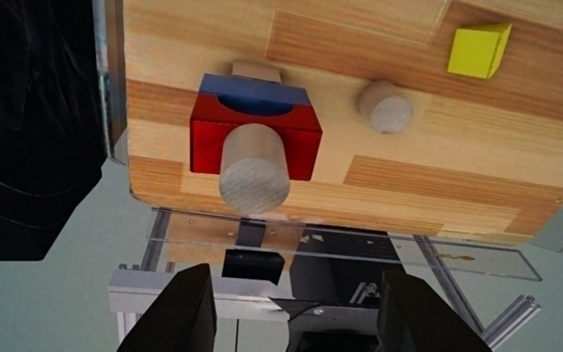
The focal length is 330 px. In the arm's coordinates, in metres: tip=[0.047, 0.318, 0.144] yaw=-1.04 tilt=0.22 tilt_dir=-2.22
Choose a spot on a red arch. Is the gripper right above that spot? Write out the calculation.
Red arch: pixel (299, 157)
Going straight down, the gripper lands at: (281, 174)
Gap right in the picture: about 0.008 m
Gap up in the picture: about 0.010 m
Picture right, in the arm's axes = (cos(yaw), sin(yaw)) = (cos(-1.04), sin(-1.04)) = (0.506, -0.862)
Picture up, in the arm's axes = (-sin(yaw), cos(yaw)) = (0.862, 0.506)
Move = gap right * picture right + gap up * picture up = 0.008 * (0.506, -0.862) + 0.010 * (0.862, 0.506) = (0.013, -0.002) m
New position = tip + move = (0.047, 0.318) + (0.013, -0.002) = (0.060, 0.316) m
Length of the move = sqrt(0.013^2 + (-0.002)^2) = 0.013 m
Lined up (within 0.02 m)? 0.013 < 0.02, so yes
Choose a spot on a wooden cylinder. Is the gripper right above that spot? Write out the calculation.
Wooden cylinder: pixel (249, 144)
Going straight down, the gripper lands at: (281, 174)
Gap right in the picture: about -0.015 m
Gap up in the picture: about 0.028 m
Picture right, in the arm's axes = (cos(yaw), sin(yaw)) = (cos(-1.04), sin(-1.04)) = (0.506, -0.862)
Picture up, in the arm's axes = (-sin(yaw), cos(yaw)) = (0.862, 0.506)
Move = gap right * picture right + gap up * picture up = -0.015 * (0.506, -0.862) + 0.028 * (0.862, 0.506) = (0.017, 0.027) m
New position = tip + move = (0.047, 0.318) + (0.017, 0.027) = (0.064, 0.345) m
Length of the move = sqrt(0.017^2 + 0.027^2) = 0.032 m
Lined up (within 0.02 m)? 0.032 >= 0.02, so no
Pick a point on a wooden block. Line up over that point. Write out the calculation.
Wooden block: pixel (270, 75)
Going straight down, the gripper lands at: (281, 174)
Gap right in the picture: about -0.002 m
Gap up in the picture: about 0.027 m
Picture right, in the arm's axes = (cos(yaw), sin(yaw)) = (cos(-1.04), sin(-1.04)) = (0.506, -0.862)
Picture up, in the arm's axes = (-sin(yaw), cos(yaw)) = (0.862, 0.506)
Move = gap right * picture right + gap up * picture up = -0.002 * (0.506, -0.862) + 0.027 * (0.862, 0.506) = (0.022, 0.015) m
New position = tip + move = (0.047, 0.318) + (0.022, 0.015) = (0.069, 0.333) m
Length of the move = sqrt(0.022^2 + 0.015^2) = 0.027 m
Lined up already (within 0.02 m)? 0.027 >= 0.02, so no
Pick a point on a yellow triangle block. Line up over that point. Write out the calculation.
Yellow triangle block: pixel (474, 59)
Going straight down, the gripper lands at: (281, 174)
Gap right in the picture: about 0.132 m
Gap up in the picture: about 0.031 m
Picture right, in the arm's axes = (cos(yaw), sin(yaw)) = (cos(-1.04), sin(-1.04)) = (0.506, -0.862)
Picture up, in the arm's axes = (-sin(yaw), cos(yaw)) = (0.862, 0.506)
Move = gap right * picture right + gap up * picture up = 0.132 * (0.506, -0.862) + 0.031 * (0.862, 0.506) = (0.094, -0.098) m
New position = tip + move = (0.047, 0.318) + (0.094, -0.098) = (0.141, 0.220) m
Length of the move = sqrt(0.094^2 + (-0.098)^2) = 0.136 m
Lined up already (within 0.02 m)? 0.136 >= 0.02, so no
